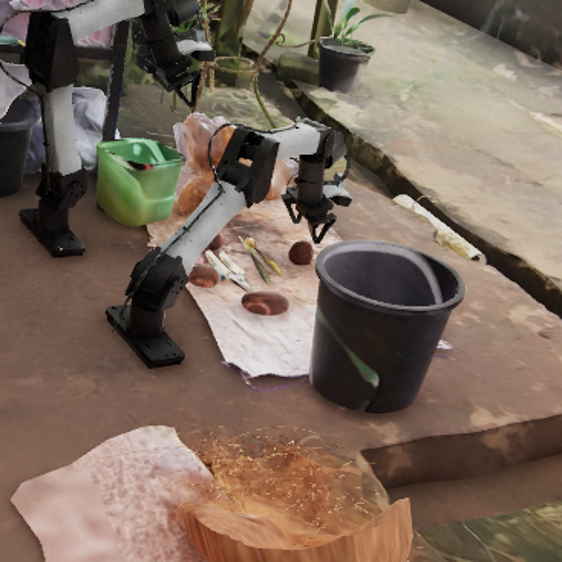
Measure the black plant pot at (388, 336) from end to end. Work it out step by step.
True span ≈ 33.6 cm
Edge pixels: (382, 413), (392, 242)
Span in the image = √((392 − 382)² + (413 − 242)²) = 171 px
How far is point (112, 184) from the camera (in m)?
2.35
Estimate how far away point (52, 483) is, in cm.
154.1
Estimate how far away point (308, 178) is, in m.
2.27
